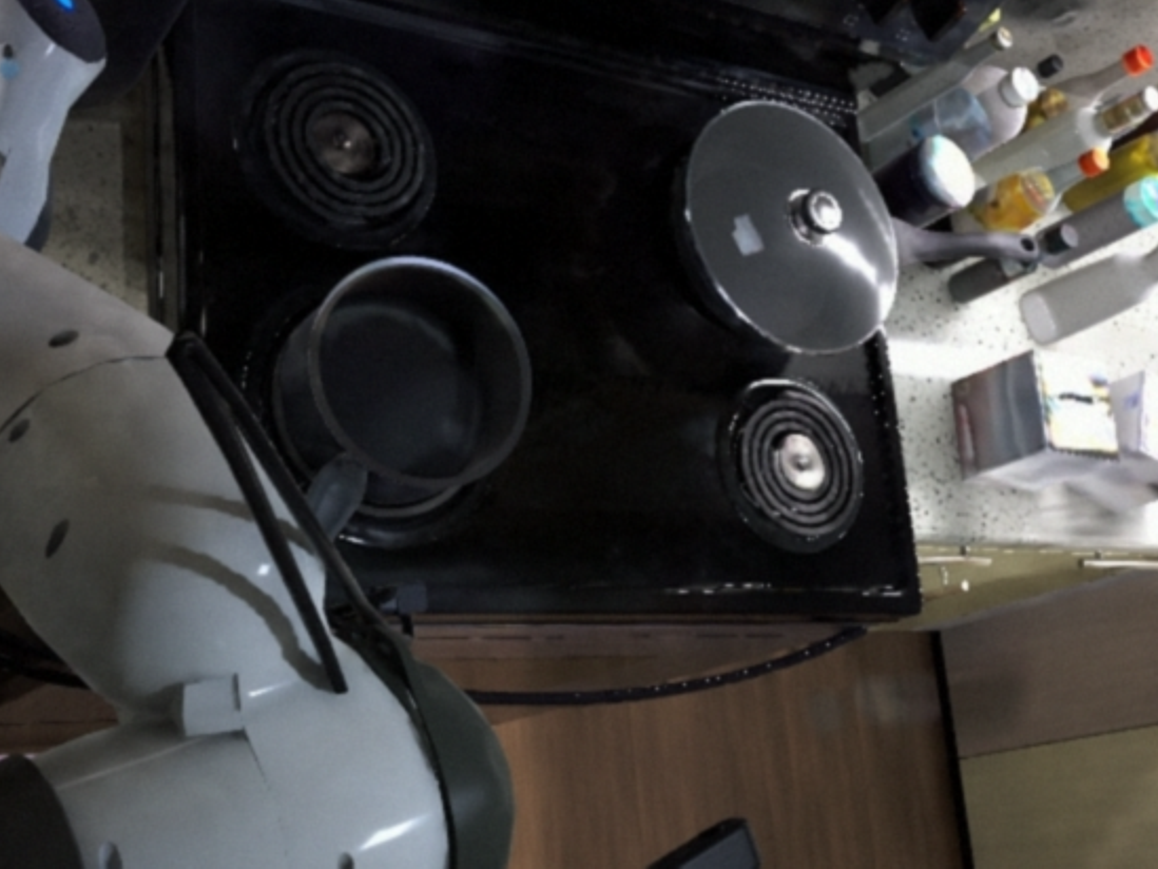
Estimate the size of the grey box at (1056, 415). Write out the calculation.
Real size ≈ 17.3 cm
Opposite edges: (955, 430), (1111, 408)
Size in pixels = √((1111 − 955)² + (430 − 408)²) = 158 px
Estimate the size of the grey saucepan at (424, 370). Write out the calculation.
Real size ≈ 20.2 cm
Opposite edges: (289, 428), (518, 330)
Size in pixels = √((518 − 289)² + (428 − 330)²) = 249 px
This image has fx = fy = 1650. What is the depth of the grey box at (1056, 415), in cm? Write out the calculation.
Depth = focal length × real size / size in pixels = 1650 × 17.3 / 158 = 180.7 cm
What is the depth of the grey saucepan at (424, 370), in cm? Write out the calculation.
Depth = focal length × real size / size in pixels = 1650 × 20.2 / 249 = 133.9 cm
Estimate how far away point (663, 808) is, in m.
2.52
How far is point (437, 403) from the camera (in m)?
1.40
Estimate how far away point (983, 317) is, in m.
1.96
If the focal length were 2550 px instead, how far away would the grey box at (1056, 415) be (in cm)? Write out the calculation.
Depth = focal length × real size / size in pixels = 2550 × 17.3 / 158 = 279.2 cm
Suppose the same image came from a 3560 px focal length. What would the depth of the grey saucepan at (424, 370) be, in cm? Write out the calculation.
Depth = focal length × real size / size in pixels = 3560 × 20.2 / 249 = 288.8 cm
